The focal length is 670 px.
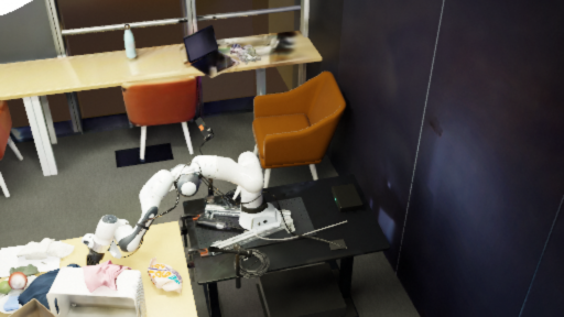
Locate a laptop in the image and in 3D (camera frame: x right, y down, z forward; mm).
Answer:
(209, 67), at (-515, -649, 4760)

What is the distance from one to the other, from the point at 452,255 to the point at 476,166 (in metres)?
0.612

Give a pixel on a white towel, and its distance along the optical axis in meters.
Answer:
[28,250], 3.287 meters

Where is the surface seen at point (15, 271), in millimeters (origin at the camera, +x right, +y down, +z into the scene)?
(-1297, 550, 3251)

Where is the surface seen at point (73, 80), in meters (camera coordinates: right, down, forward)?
(-1.450, -0.539, 4.631)

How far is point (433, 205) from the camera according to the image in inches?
141.27

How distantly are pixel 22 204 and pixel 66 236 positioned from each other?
0.495m

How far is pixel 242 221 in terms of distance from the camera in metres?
3.460

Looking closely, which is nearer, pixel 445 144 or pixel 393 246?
pixel 445 144

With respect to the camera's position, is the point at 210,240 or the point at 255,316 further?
the point at 255,316

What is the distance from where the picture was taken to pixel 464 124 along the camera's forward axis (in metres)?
3.130

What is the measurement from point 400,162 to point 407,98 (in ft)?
1.391

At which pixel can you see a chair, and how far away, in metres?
(282, 127), 4.750 metres

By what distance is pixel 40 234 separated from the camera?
4497 millimetres

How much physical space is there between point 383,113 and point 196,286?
157.8 centimetres

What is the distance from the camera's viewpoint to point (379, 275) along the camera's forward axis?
4270mm

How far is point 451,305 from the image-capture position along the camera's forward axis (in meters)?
3.598

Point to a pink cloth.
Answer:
(102,277)

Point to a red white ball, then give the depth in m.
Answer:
(17, 283), 3.119 m

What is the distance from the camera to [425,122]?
3504 millimetres

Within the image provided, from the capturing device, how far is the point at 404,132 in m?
3.773

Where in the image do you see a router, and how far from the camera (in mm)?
(346, 197), 3673 mm

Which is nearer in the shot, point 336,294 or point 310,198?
point 310,198
